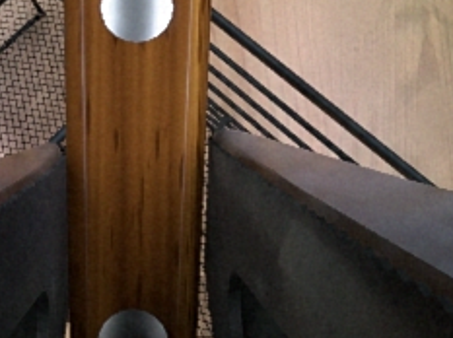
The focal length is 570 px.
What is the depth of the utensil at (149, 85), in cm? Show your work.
True size ~ 1.5 cm
Edge pixels: (64, 85), (207, 85)
Size in pixels = 207 - 64 = 143 px
Distance from the camera = focal length * true size / size in pixels = 570 * 1.5 / 143 = 6.0 cm
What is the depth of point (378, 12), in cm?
31.1
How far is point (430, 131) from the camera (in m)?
0.293
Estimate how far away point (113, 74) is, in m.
0.059
